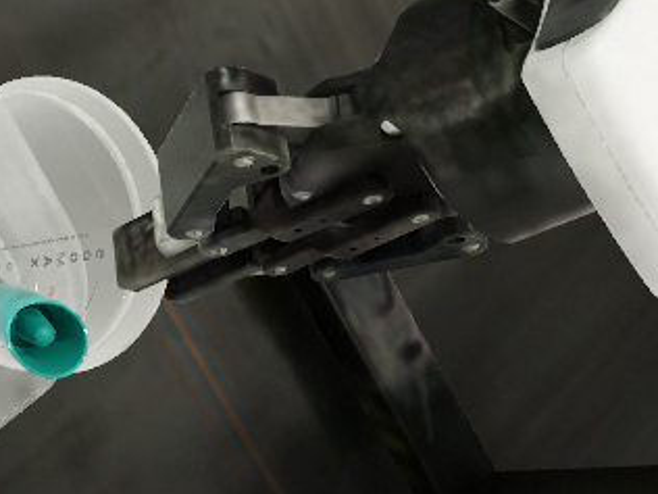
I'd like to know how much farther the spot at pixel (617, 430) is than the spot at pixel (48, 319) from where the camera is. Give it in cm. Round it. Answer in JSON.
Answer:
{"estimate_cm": 88}
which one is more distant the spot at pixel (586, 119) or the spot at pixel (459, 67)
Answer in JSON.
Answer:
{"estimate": "spot at pixel (459, 67)"}
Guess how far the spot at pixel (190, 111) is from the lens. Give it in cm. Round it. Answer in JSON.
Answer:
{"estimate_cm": 39}
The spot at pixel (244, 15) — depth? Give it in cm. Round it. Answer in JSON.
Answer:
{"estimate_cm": 106}
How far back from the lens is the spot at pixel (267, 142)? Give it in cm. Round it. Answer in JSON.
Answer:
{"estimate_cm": 38}
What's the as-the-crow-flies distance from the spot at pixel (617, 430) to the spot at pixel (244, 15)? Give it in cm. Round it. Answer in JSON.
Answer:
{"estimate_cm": 52}
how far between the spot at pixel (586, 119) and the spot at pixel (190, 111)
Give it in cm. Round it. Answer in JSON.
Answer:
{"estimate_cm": 13}
